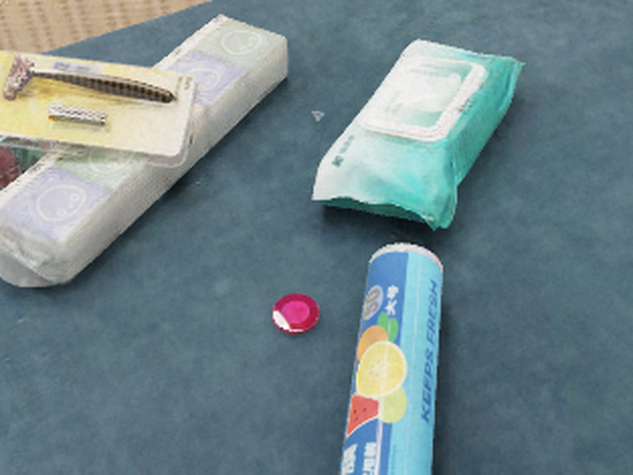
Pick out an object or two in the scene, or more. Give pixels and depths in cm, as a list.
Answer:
- green wet wipes pack (401,122): 55.8 cm
- yellow razor package (138,106): 59.3 cm

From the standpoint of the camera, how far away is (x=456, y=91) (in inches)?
22.70

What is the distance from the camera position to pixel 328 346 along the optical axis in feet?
1.653

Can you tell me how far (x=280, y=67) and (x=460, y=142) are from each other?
0.628 feet

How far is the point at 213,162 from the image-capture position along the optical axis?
2.060 feet

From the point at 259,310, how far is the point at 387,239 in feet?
0.340

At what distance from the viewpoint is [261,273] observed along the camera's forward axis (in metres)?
0.547

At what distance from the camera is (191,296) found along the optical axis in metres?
0.538

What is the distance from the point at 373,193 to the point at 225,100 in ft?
0.512

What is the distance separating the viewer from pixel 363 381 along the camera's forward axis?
0.439 metres

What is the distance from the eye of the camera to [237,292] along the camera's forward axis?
53.8cm

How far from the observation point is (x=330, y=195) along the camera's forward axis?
0.549 metres

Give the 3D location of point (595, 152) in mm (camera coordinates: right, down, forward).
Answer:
(208, -64, 608)

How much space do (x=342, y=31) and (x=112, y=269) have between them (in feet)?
1.079

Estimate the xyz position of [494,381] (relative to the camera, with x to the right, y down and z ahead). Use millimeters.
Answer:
(103, 83, 481)

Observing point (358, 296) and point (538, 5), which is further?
point (538, 5)
